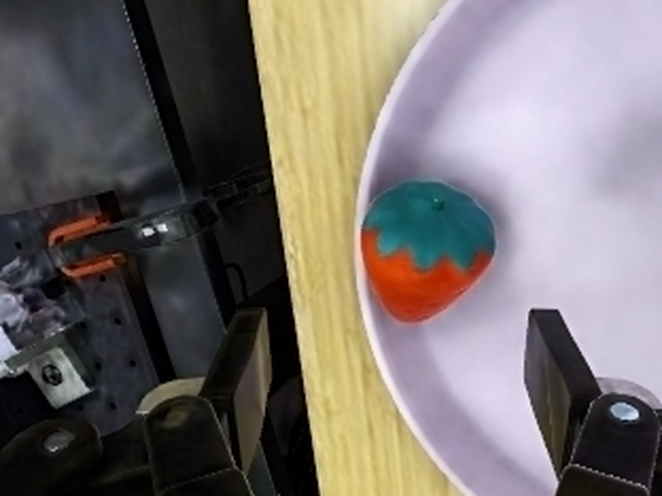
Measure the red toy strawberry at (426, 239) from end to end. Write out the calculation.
True size: about 4.6 cm
Edge pixels: (374, 292), (470, 196)
Apparent size = sqrt((470 - 374)^2 + (292 - 196)^2) = 136 px
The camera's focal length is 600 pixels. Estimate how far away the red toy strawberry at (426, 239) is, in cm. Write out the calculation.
Distance from the camera = focal length * true size / apparent size = 600 * 4.6 / 136 = 20.3 cm
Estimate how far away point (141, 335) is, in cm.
32.1
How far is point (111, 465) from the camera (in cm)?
10.2
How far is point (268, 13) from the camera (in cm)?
22.5
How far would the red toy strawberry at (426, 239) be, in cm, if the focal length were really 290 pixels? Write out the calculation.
Distance from the camera = focal length * true size / apparent size = 290 * 4.6 / 136 = 9.8 cm
